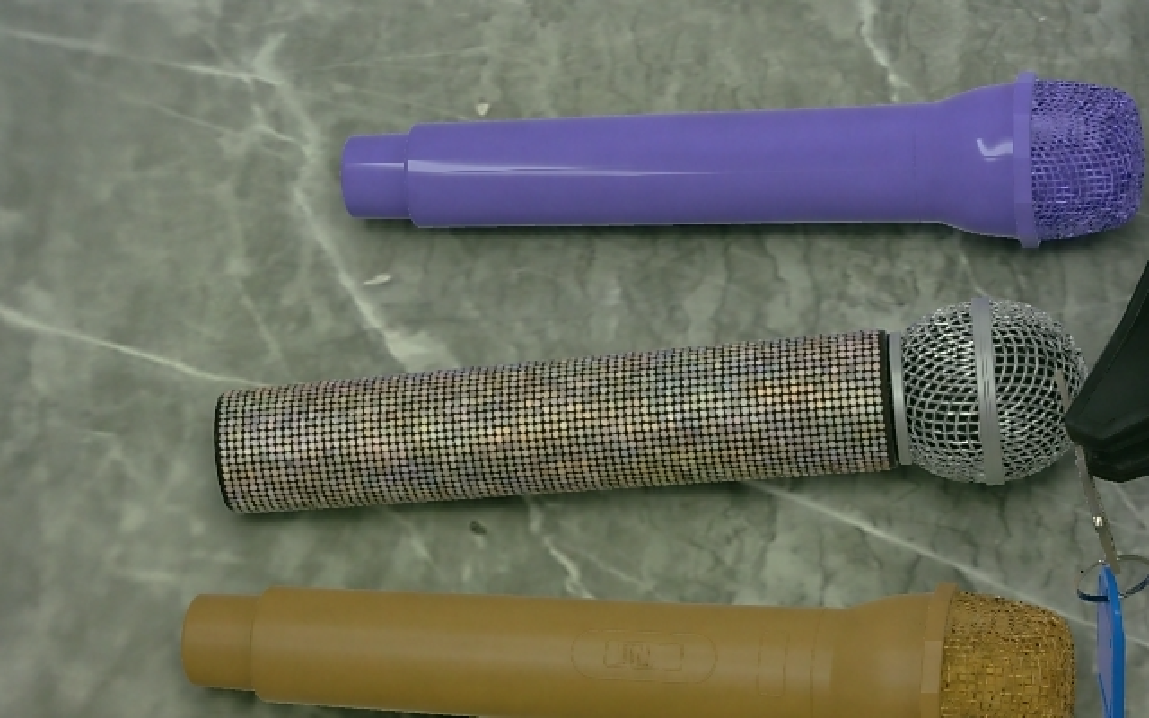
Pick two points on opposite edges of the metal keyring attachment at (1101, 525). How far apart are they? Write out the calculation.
Real size ≈ 3.2 cm
Endpoints: (1075, 441), (1117, 576)
Size in pixels = √((1117 - 1075)² + (576 - 441)²) = 141 px
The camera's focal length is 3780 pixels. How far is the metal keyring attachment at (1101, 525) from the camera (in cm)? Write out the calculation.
Depth = focal length × real size / size in pixels = 3780 × 3.2 / 141 = 85.8 cm
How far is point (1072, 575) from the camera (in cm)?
101.6
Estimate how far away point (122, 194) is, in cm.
116.1
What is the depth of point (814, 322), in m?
1.09
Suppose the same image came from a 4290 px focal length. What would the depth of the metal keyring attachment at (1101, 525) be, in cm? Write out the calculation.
Depth = focal length × real size / size in pixels = 4290 × 3.2 / 141 = 97.4 cm
